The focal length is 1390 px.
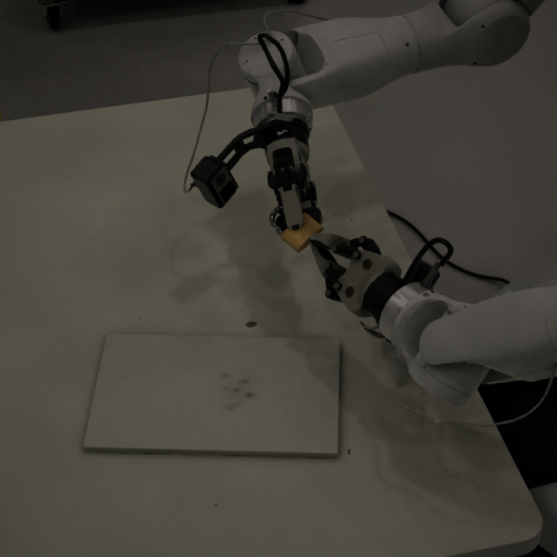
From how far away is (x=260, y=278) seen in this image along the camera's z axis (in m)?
1.89

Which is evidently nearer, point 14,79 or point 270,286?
point 270,286

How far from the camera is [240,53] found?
71.89 inches

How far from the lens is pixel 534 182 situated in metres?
3.10

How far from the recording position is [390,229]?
6.446 ft

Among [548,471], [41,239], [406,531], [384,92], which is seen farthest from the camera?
[384,92]

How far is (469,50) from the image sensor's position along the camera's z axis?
1.90 m

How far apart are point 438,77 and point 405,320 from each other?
1973mm

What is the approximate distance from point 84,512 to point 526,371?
20.36 inches

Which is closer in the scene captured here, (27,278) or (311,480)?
(311,480)

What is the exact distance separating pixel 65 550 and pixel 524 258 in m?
1.59

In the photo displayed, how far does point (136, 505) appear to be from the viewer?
157.4 centimetres

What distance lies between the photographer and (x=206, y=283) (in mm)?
1877

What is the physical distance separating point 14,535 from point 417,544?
0.45m

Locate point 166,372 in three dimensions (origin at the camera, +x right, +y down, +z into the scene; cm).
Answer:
(-13.9, 11.7, 173.0)

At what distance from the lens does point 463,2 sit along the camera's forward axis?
1.90 metres

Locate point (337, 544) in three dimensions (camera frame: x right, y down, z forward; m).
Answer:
(0.065, 0.292, 1.527)
